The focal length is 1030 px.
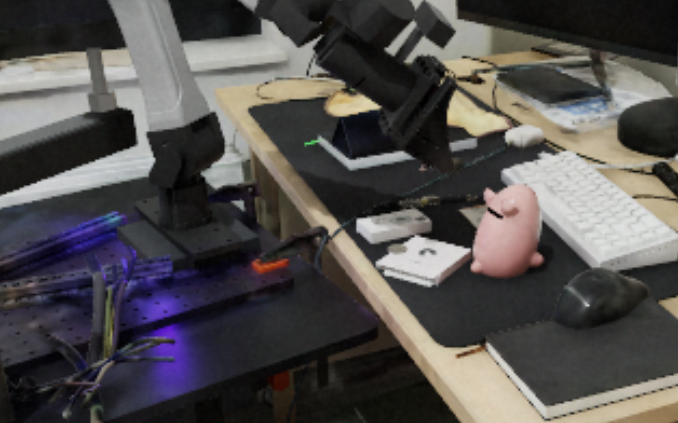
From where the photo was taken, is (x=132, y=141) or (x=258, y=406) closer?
(x=132, y=141)

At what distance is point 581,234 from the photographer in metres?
1.281

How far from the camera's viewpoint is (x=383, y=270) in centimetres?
126.5

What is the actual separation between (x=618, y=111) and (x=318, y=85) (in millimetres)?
590

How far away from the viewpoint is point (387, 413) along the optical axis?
2277 millimetres

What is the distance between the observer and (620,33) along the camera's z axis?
170.0 cm

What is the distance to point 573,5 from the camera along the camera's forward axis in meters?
1.761

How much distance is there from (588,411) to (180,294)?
0.537 meters

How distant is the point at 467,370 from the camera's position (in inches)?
41.61

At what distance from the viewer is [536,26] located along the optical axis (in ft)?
6.053

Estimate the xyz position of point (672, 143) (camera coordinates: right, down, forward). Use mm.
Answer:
(518, -107, 1552)

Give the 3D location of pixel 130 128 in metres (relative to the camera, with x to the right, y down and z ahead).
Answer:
(-0.120, -0.048, 0.626)

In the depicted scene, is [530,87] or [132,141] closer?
[132,141]

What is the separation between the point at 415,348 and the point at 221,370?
21.4 centimetres

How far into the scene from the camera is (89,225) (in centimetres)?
141.6

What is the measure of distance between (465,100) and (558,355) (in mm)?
858

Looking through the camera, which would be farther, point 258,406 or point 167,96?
point 258,406
